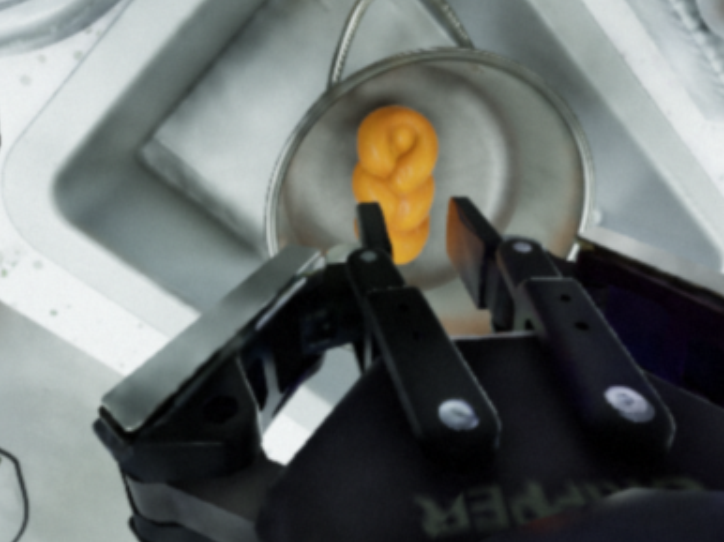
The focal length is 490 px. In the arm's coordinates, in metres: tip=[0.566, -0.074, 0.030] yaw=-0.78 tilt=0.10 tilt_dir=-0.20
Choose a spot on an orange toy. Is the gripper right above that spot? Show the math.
Orange toy: pixel (383, 135)
Spot straight below the gripper: (380, 180)
Error right in the image ~ 0.002 m
Error up in the image ~ 0.020 m
Image right, in the arm's axes = (cos(yaw), sin(yaw)) = (cos(-0.78), sin(-0.78)) = (0.711, -0.703)
Image up, in the arm's axes = (-sin(yaw), cos(yaw)) = (0.703, 0.711)
Move = error right * image right + error up * image up = 0.002 * (0.711, -0.703) + 0.020 * (0.703, 0.711) = (0.015, 0.013) m
New position = tip + move = (0.566, -0.074) + (0.015, 0.013) = (0.581, -0.061) m
Length of the move = sqrt(0.015**2 + 0.013**2) = 0.01985 m
Lined up (within 0.02 m)? 0.01985 < 0.02, so yes
